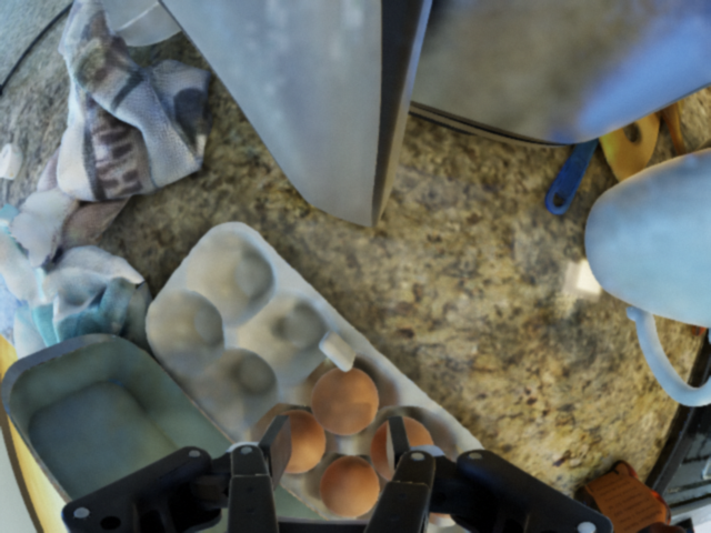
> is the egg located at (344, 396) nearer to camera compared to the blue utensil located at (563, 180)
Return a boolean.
True
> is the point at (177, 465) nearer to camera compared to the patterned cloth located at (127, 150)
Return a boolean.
True
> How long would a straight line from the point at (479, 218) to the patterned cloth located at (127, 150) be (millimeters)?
~237 mm
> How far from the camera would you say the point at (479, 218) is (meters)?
It's roughly 0.192 m from the lens.
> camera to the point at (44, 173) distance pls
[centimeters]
Approximately 19.4 cm.
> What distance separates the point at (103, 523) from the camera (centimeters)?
Maybe 4.7 cm.
